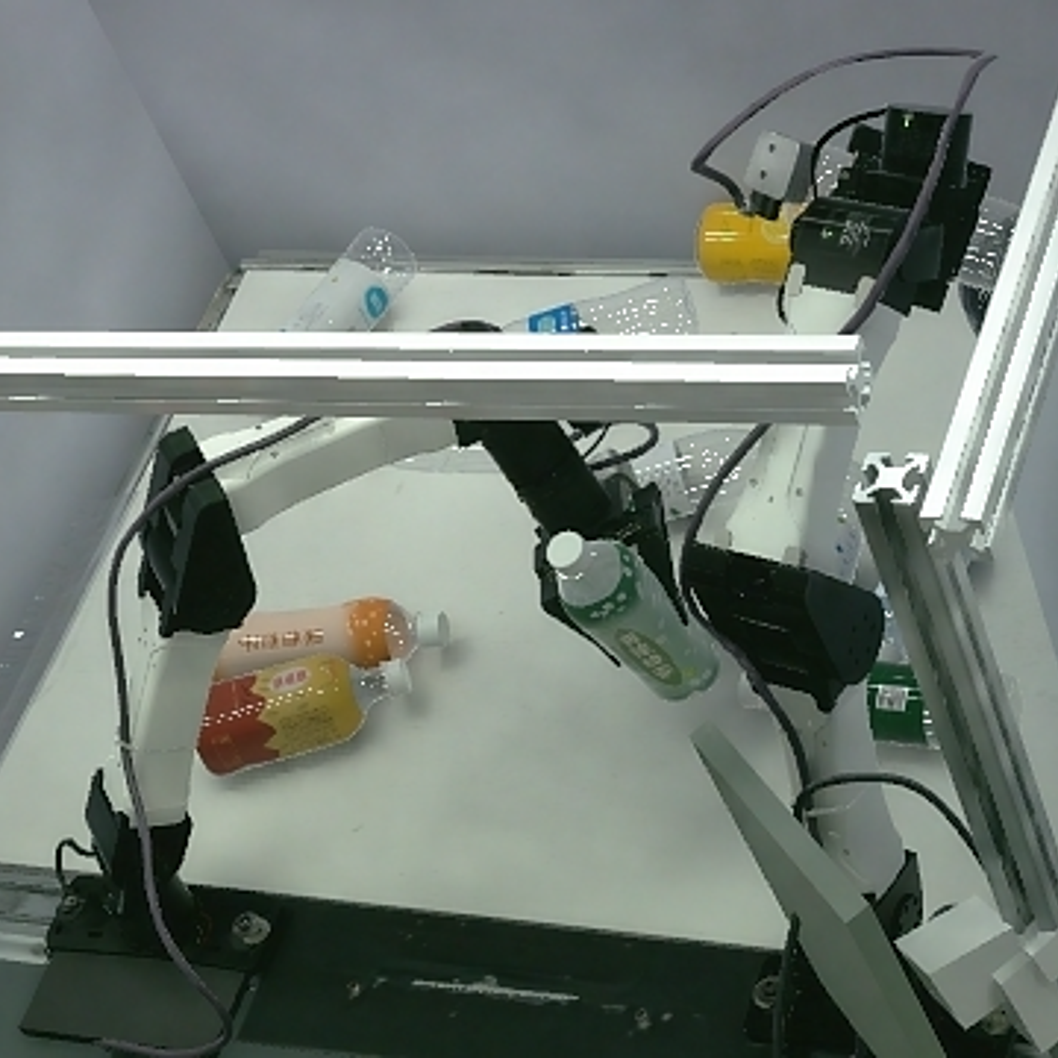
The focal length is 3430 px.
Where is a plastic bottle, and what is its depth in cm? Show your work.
Location: (260, 703)
Edges: (279, 664), (304, 751)
Span in the image = √((304 - 279)² + (751 - 664)²) = 91 px
Physical span ≈ 7.6 cm
Distance = focal length · physical span / span in the image = 3430 · 7.6 / 91 = 286.5 cm
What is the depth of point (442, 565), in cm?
296.5
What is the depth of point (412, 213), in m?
3.231
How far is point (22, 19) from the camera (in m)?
3.061
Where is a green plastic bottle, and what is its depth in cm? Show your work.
Location: (615, 586)
Edges: (610, 652), (666, 595)
Span in the image = √((666 - 610)² + (652 - 595)²) = 80 px
Physical span ≈ 6.0 cm
Distance = focal length · physical span / span in the image = 3430 · 6.0 / 80 = 257.2 cm
